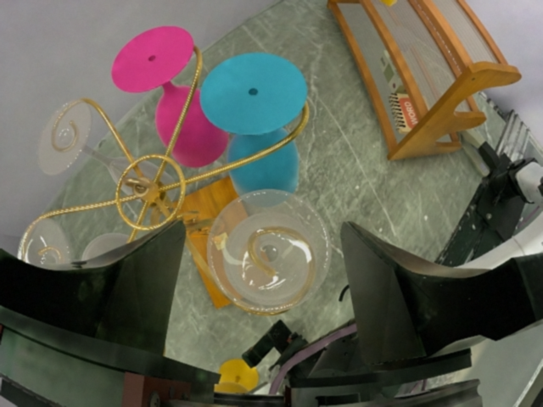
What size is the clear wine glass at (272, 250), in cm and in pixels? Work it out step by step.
Real size ≈ 6.9 cm
Opposite edges: (207, 250), (331, 250)
Size in the image = 331 - 207 = 124 px
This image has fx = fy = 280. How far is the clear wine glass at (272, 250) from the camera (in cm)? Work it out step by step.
Depth = focal length * real size / size in the image = 280 * 6.9 / 124 = 15.6 cm
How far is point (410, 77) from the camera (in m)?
0.39
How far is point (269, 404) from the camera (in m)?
0.09
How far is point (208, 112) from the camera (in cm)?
17.5
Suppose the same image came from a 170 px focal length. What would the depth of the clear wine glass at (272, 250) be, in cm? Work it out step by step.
Depth = focal length * real size / size in the image = 170 * 6.9 / 124 = 9.5 cm
